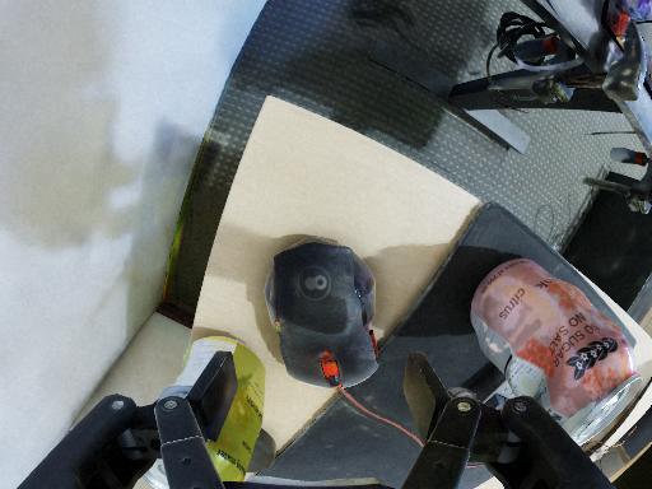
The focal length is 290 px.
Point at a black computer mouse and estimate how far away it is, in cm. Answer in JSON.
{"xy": [301, 285], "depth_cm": 15.3}
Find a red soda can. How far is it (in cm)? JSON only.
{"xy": [554, 362], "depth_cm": 10.2}
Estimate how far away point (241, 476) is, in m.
0.119
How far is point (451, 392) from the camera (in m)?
0.087
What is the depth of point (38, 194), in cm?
26.8
